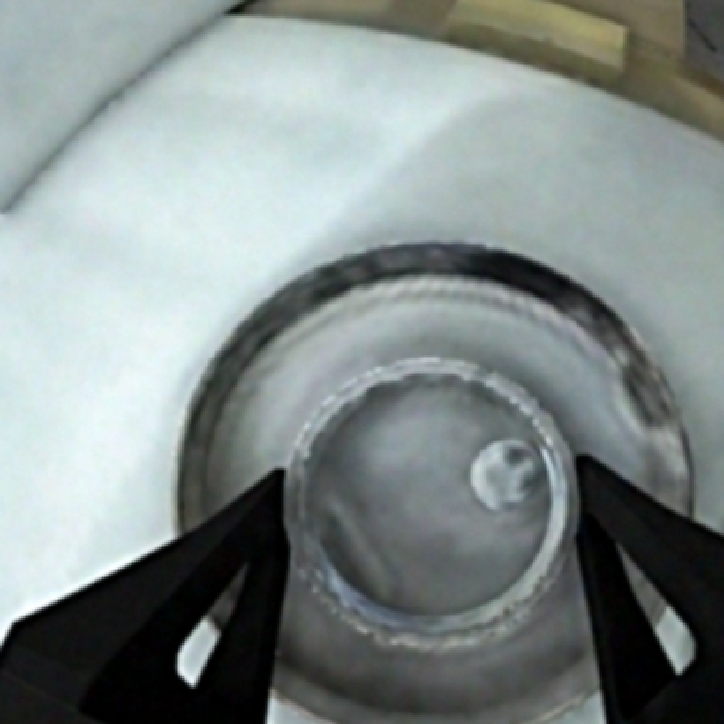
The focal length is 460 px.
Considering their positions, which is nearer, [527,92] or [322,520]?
[322,520]

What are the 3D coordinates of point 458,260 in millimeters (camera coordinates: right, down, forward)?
(25, -27, 118)

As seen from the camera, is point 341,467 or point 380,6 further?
point 380,6

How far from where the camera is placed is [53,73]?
0.476 feet

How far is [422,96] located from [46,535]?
217mm

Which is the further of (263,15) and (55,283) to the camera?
(263,15)

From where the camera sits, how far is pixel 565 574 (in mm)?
104

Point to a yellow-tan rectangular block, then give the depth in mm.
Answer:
(560, 32), 144 mm

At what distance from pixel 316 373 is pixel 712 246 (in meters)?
0.139

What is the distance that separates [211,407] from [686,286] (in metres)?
0.150

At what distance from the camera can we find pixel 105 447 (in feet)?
0.466

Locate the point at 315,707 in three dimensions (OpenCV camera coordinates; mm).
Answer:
(-15, 89, 97)

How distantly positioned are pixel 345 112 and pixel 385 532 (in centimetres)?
14.3

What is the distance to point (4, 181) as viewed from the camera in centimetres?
16.4

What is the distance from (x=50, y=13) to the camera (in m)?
0.122

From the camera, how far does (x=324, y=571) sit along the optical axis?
10.7 cm

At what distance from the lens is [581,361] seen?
11.5 centimetres

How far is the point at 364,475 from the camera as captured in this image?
4.66 inches
